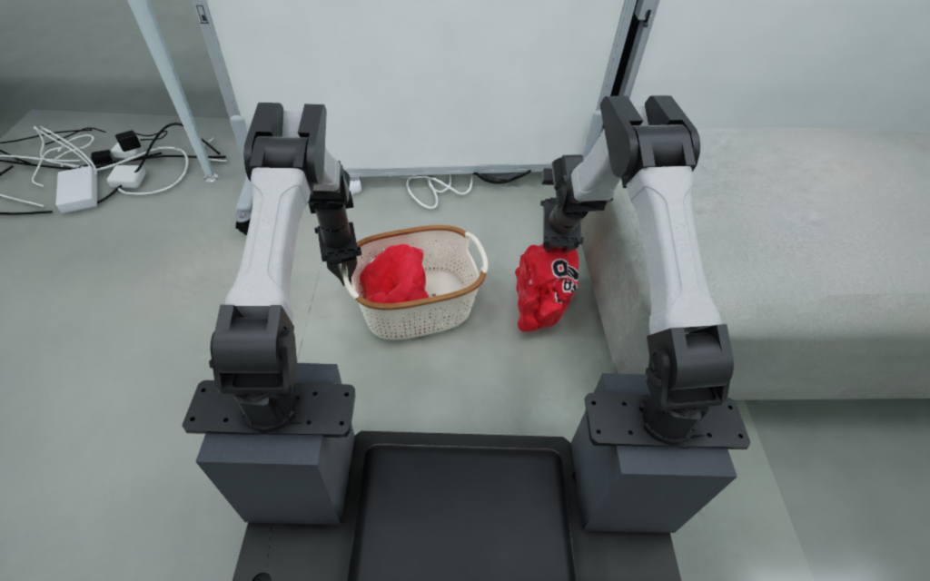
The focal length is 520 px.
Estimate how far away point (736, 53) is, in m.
1.34
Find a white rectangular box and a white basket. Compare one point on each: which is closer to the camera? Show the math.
White rectangular box: pixel (76, 178), depth ≈ 147.2 cm
White basket: pixel (459, 301), depth ≈ 114.1 cm
Compare the depths: 114.1 < 147.2
Answer: white basket
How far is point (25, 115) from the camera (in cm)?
172.8
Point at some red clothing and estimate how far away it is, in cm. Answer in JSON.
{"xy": [538, 273], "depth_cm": 111.5}
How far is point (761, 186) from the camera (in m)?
1.02
